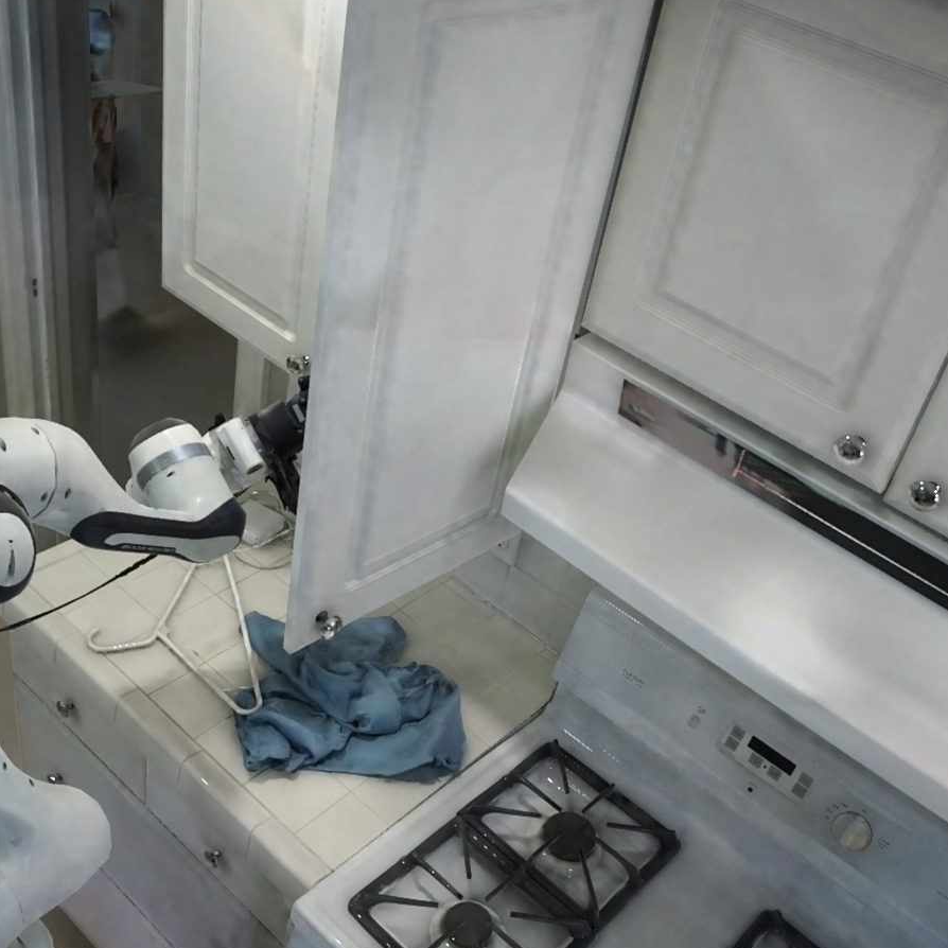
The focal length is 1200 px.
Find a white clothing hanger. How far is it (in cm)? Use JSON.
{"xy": [162, 635], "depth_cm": 190.5}
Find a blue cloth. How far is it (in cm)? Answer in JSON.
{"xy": [385, 748], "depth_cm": 178.7}
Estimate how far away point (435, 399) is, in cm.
122.8
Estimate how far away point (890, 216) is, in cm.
105.5
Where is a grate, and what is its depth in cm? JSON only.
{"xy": [604, 788], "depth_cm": 183.2}
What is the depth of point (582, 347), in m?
1.334
